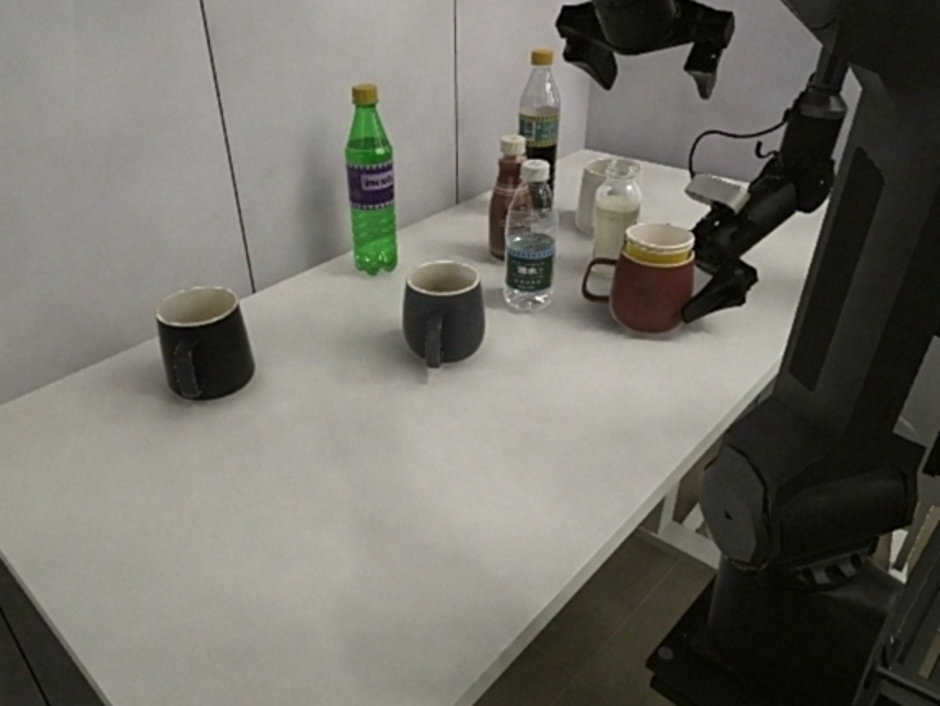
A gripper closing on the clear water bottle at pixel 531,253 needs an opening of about six centimetres.
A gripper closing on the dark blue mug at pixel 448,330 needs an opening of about nine centimetres.
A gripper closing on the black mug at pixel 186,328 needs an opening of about nine centimetres.
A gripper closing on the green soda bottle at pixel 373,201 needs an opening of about six centimetres.
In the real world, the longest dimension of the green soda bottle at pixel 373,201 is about twenty-four centimetres.
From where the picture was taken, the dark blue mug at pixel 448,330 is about seventy-seven centimetres away.
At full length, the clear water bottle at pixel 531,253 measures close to eighteen centimetres.
